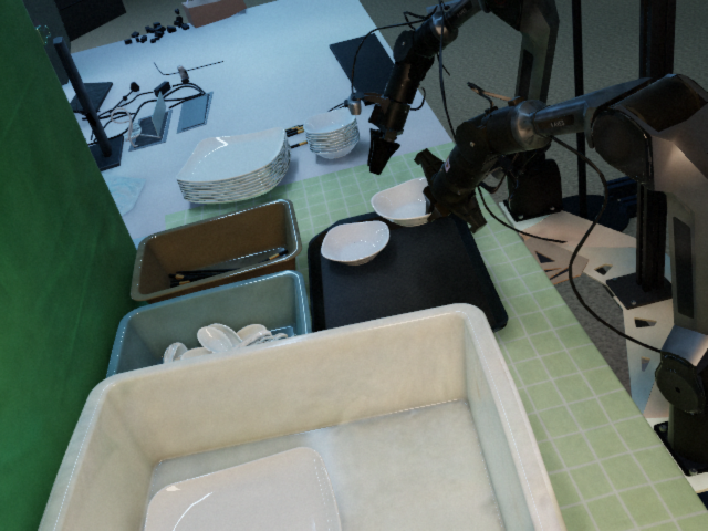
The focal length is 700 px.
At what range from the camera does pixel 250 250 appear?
1387 millimetres

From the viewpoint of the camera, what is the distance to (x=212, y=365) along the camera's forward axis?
90.6 centimetres

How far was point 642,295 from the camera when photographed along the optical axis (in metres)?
1.056

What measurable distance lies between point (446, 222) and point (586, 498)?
0.646m

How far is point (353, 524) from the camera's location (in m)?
0.826

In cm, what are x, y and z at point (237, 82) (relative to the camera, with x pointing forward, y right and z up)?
(234.9, -39.3, 61.6)

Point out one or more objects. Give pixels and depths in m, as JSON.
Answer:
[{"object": "white spoon", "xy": [207, 334], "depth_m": 1.143}, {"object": "white dish", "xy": [409, 197], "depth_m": 1.188}, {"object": "plate", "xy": [238, 149], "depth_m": 1.701}, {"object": "monitor stand", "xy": [106, 159], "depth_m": 1.975}]

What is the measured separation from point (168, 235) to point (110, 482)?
0.601m

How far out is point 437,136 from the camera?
1.669 meters

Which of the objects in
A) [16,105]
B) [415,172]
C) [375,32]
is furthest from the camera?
[375,32]

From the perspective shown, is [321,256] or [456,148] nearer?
[456,148]

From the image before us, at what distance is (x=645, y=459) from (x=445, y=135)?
3.310ft

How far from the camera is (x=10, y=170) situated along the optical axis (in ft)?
3.041

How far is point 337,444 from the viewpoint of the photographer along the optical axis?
0.935 m

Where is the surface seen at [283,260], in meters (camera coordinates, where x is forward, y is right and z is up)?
(1.181, -0.119, 0.008)

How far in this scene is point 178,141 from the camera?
2.013 metres

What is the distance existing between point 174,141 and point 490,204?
1.052 m

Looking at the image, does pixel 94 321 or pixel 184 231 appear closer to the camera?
pixel 94 321
